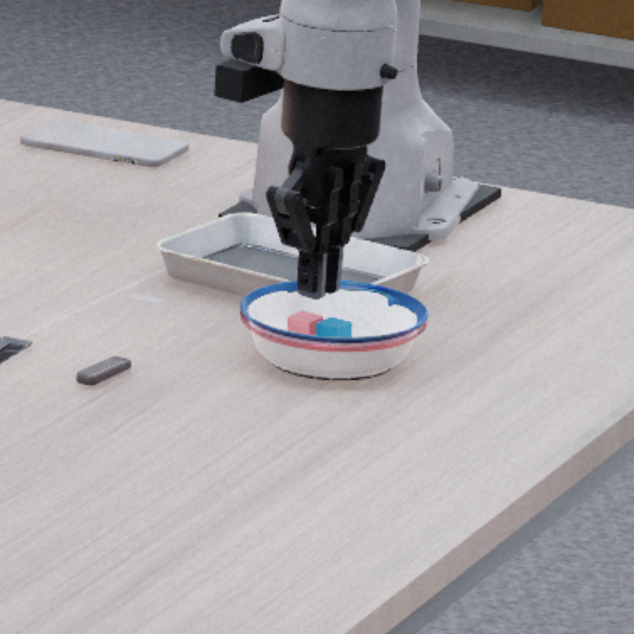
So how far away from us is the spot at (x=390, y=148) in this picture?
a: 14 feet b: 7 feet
a
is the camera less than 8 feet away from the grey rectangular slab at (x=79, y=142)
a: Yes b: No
b
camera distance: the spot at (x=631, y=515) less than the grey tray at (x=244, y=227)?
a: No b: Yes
a
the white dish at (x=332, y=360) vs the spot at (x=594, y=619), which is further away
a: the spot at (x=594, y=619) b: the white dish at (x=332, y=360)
a
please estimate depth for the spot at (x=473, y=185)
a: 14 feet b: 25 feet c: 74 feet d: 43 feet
a
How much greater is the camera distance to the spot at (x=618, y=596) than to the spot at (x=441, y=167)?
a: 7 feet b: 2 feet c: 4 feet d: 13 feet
c
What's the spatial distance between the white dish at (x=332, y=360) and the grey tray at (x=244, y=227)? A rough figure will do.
1 foot
